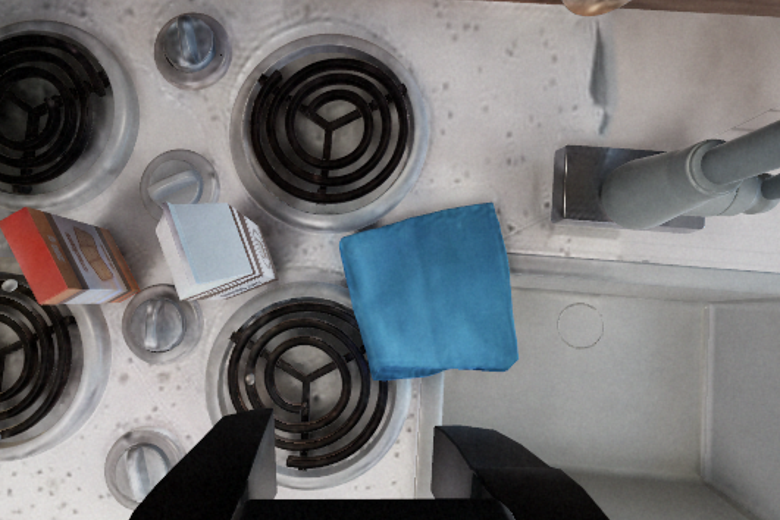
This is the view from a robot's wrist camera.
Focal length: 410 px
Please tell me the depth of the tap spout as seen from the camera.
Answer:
Estimated at 17.9cm.
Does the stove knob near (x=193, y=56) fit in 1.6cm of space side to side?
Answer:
no
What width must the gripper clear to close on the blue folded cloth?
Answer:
Around 10.3cm, I'd say.
